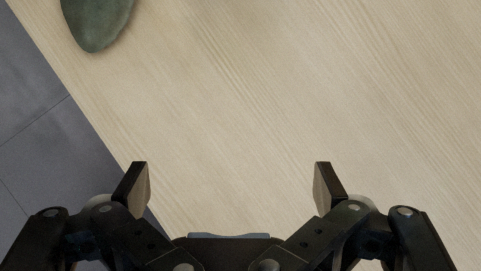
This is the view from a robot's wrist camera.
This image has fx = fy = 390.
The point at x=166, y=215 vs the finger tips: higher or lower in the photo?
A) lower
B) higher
A
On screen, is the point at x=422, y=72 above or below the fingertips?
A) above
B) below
A
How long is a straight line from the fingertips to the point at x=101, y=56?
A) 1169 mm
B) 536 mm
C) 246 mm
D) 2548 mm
C
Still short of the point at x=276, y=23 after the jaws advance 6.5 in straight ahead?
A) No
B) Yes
B
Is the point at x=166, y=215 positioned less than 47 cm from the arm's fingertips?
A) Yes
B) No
A
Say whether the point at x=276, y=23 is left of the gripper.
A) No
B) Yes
A
